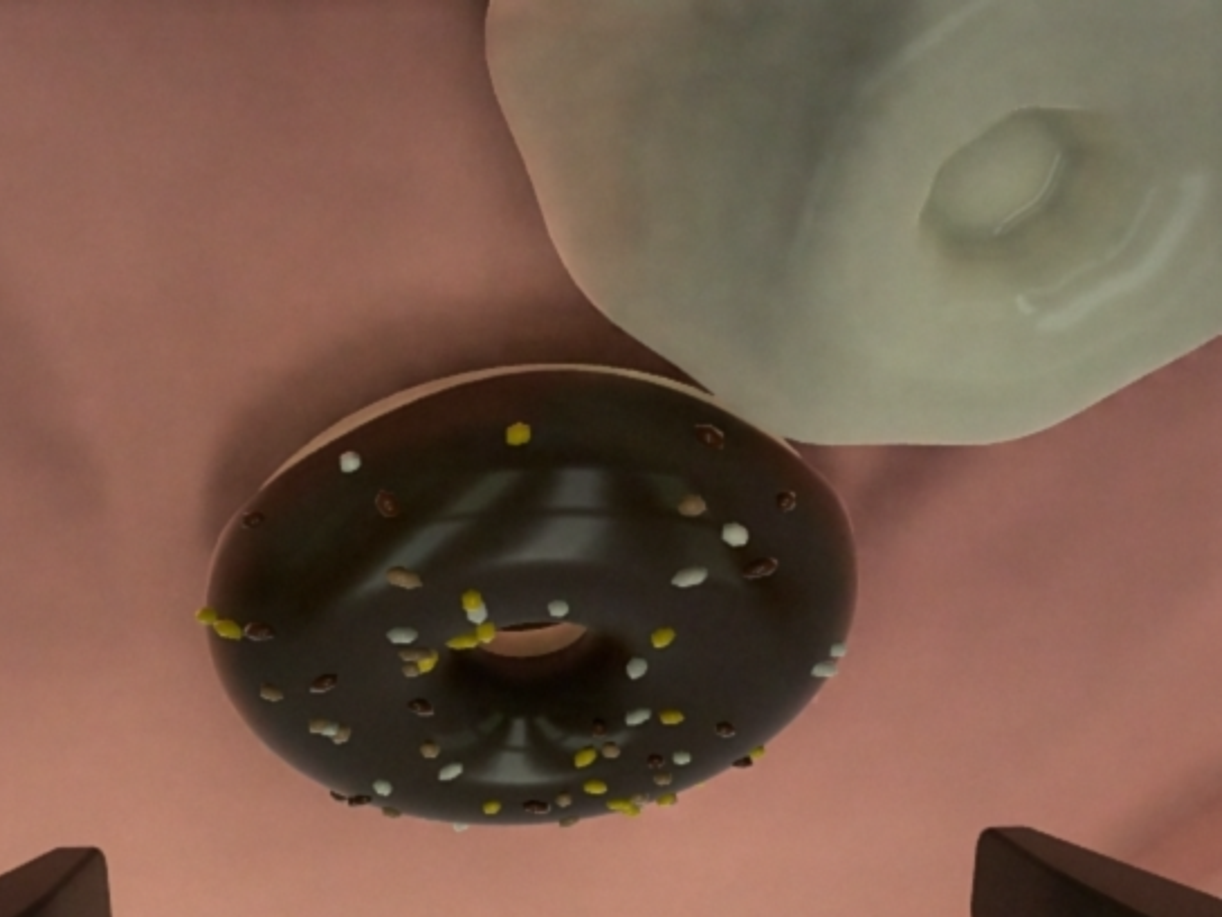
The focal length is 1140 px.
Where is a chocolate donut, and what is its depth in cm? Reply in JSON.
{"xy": [376, 643], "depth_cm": 10.7}
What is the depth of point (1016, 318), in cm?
7.2
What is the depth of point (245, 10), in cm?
8.4
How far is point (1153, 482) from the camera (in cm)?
12.4
